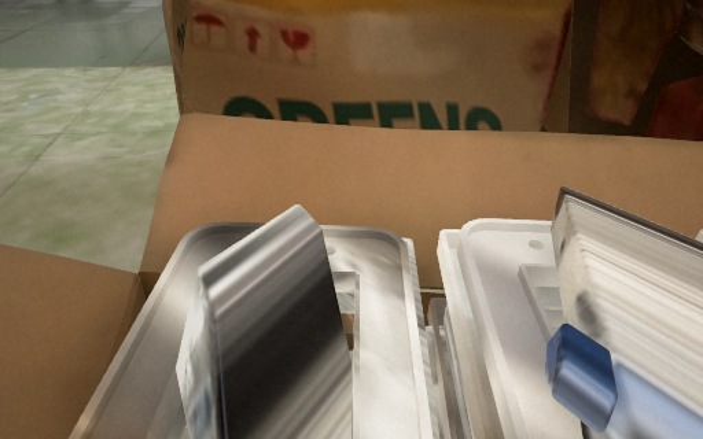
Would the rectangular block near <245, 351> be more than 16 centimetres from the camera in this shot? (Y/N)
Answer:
N
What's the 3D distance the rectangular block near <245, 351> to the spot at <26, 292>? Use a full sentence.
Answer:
A straight line from the rectangular block near <245, 351> to the spot at <26, 292> would be 10.8 centimetres long.
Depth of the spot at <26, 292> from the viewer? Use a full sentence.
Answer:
From the lens, the spot at <26, 292> is about 14.2 centimetres away.
